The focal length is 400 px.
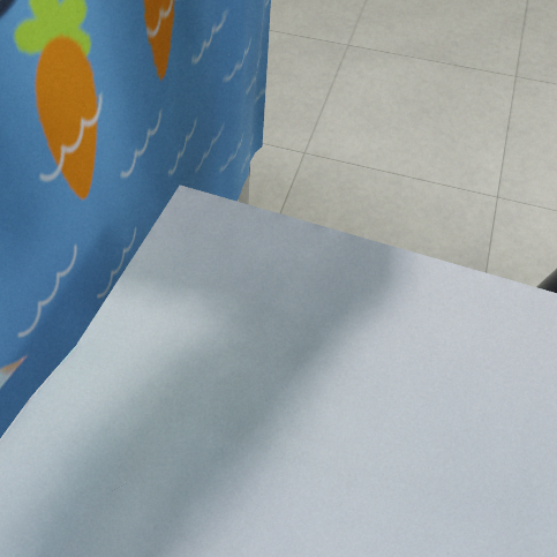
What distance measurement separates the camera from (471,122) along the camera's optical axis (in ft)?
5.38

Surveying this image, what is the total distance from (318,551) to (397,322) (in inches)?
4.82

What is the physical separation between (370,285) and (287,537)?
14.0 cm

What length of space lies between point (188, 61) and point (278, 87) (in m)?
1.34

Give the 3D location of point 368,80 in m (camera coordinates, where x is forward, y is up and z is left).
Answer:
(1.750, 0.624, -0.279)

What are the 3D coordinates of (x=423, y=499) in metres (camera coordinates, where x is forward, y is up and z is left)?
(0.165, -0.099, -0.062)

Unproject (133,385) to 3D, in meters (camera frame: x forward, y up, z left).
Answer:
(0.184, -0.054, 0.073)

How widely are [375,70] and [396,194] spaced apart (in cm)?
59.4

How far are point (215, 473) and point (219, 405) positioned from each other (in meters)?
0.03

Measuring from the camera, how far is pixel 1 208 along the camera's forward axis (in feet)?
0.71

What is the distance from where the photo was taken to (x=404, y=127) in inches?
63.18

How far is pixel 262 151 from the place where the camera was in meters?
1.49

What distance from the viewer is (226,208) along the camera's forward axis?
0.26m

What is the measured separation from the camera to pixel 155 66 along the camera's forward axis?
0.36 meters

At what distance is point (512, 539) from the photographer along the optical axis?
0.521 ft

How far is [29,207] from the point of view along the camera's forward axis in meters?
0.24

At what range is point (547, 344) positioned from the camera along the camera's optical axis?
0.729 feet
